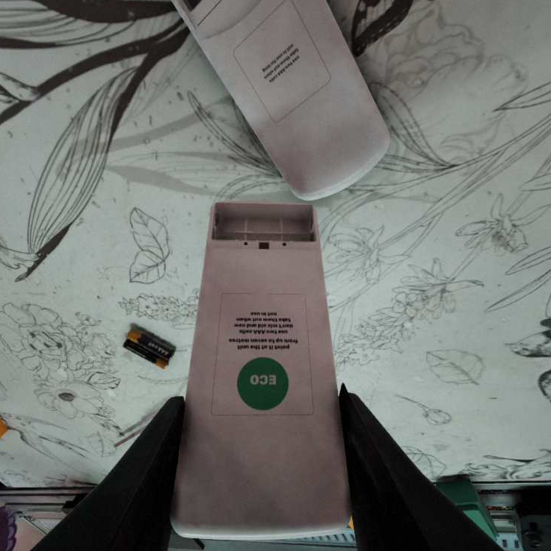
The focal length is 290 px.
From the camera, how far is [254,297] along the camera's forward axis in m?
0.111

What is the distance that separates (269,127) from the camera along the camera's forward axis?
0.145 metres

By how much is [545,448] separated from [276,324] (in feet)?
0.974

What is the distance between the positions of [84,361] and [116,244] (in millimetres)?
156

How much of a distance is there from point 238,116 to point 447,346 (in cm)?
21.3

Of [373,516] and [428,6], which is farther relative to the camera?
[428,6]

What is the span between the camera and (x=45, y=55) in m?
0.163

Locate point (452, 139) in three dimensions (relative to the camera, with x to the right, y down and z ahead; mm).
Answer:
(94, -72, 152)

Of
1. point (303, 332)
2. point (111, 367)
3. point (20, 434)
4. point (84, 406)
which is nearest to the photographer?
point (303, 332)

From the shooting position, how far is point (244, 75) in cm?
13.6

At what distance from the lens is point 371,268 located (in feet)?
0.640

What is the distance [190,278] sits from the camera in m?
0.223

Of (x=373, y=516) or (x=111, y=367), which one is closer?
(x=373, y=516)

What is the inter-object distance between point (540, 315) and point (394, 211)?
0.122 metres

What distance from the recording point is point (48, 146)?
190mm

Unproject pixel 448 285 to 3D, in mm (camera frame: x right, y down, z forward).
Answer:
(114, 7, 192)

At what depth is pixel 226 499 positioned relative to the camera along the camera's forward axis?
80mm
